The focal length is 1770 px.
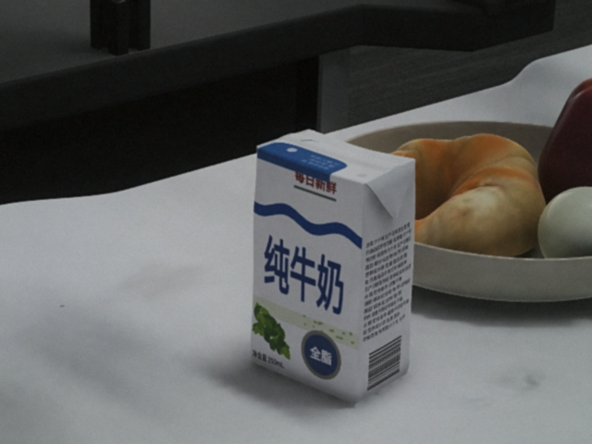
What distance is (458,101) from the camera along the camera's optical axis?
118.4 centimetres

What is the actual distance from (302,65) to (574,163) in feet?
1.87

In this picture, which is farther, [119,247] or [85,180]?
[85,180]

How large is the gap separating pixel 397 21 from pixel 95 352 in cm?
57.7

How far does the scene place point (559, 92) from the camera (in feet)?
3.96

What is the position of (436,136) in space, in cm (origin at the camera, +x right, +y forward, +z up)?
(8.2, 103.8, 5.0)

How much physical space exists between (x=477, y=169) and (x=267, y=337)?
192 millimetres

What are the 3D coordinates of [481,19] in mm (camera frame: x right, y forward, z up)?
(139, 1327, 152)

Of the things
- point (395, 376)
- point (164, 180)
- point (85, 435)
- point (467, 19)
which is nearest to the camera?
point (85, 435)

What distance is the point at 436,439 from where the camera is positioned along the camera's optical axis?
2.470 ft

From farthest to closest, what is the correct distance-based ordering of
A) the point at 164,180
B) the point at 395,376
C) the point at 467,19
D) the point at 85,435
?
the point at 467,19 > the point at 164,180 > the point at 395,376 > the point at 85,435

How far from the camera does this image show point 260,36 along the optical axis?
4.143ft

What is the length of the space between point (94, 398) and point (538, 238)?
0.831ft

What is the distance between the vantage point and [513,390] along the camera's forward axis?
0.80m

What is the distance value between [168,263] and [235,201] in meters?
0.10

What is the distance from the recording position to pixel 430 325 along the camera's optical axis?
85.8 cm

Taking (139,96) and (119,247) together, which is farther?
(139,96)

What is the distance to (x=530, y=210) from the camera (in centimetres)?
91.9

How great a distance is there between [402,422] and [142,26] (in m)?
0.50

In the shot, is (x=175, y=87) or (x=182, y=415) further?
(x=175, y=87)

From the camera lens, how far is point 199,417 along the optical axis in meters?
0.76

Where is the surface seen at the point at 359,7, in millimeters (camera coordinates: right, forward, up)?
(48, 1325, 161)

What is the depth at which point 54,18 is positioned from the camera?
1264mm
